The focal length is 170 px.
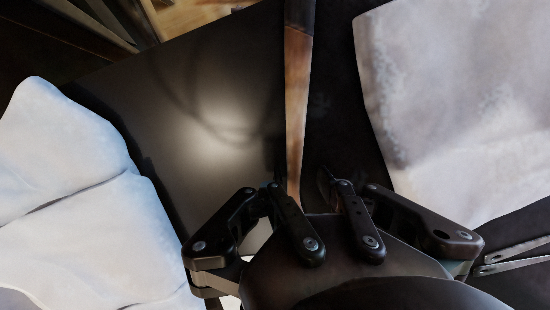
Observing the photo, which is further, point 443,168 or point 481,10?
point 443,168

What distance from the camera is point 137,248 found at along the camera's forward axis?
166 mm

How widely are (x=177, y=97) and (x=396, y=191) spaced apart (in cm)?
24.0

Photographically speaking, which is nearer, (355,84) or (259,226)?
(355,84)

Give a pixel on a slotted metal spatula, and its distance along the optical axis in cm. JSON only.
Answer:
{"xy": [527, 261], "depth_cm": 23.8}

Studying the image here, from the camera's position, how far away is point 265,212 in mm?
120

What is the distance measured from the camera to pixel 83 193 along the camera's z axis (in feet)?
0.47

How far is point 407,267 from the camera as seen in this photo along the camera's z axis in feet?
0.21

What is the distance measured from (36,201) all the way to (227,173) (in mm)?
176

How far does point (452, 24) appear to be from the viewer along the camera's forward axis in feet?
0.42

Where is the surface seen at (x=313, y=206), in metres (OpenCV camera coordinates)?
(0.045, 0.060, 0.196)

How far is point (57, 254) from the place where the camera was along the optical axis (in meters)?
0.17

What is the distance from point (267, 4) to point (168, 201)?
0.21m

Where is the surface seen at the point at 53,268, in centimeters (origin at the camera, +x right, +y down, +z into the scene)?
(-23.1, 11.8, 17.4)

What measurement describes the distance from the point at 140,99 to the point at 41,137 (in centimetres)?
8.2

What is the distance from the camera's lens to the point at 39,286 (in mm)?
187

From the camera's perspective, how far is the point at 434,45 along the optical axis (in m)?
0.13

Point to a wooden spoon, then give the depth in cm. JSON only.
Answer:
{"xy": [297, 101], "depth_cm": 14.8}

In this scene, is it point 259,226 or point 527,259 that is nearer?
point 259,226
